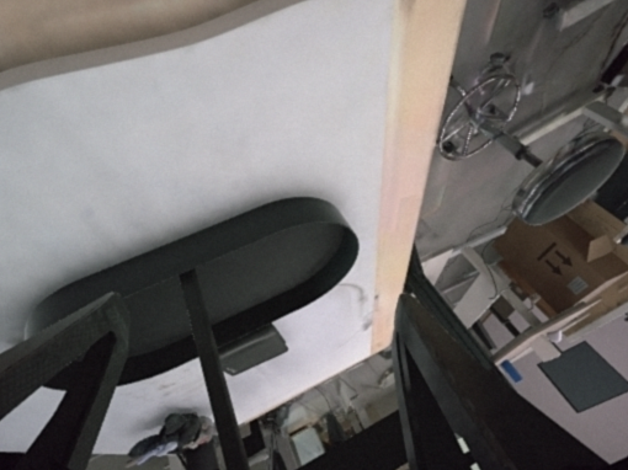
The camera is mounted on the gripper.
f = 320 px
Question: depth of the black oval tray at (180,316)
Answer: Roughly 326 mm

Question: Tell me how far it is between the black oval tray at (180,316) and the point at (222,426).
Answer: Roughly 173 mm

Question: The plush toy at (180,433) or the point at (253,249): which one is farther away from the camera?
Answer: The plush toy at (180,433)

